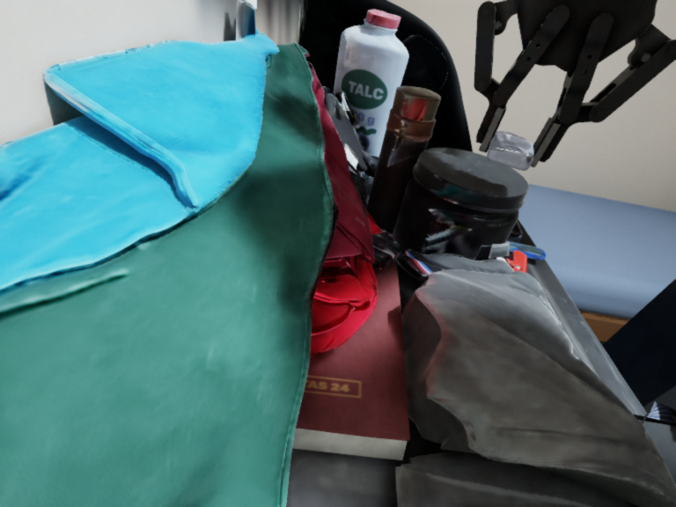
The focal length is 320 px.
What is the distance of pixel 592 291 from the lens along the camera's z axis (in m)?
1.476

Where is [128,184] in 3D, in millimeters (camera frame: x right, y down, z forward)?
(-116, -38, 179)

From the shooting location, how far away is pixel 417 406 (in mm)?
215

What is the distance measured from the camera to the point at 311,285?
0.663 feet

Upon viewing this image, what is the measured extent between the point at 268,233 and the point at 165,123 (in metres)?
0.096

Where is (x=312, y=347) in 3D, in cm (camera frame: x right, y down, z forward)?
(-1.7, 6.2, 21.3)

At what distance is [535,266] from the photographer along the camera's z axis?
0.441 metres

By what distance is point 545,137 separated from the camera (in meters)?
0.262

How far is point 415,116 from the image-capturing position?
354mm

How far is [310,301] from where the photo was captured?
0.646 feet

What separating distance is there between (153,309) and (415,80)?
1.843ft

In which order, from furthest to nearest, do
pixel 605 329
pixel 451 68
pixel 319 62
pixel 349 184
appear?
pixel 605 329, pixel 319 62, pixel 451 68, pixel 349 184

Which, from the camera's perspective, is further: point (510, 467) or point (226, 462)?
point (510, 467)

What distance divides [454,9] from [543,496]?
221.7 cm

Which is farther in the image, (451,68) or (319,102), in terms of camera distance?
(451,68)

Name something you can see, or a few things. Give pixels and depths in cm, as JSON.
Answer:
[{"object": "small translucent bottle", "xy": [511, 154], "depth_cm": 25.4}, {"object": "light blue towel", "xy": [165, 164], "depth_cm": 18.4}]

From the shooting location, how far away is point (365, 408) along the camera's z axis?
21.7 centimetres
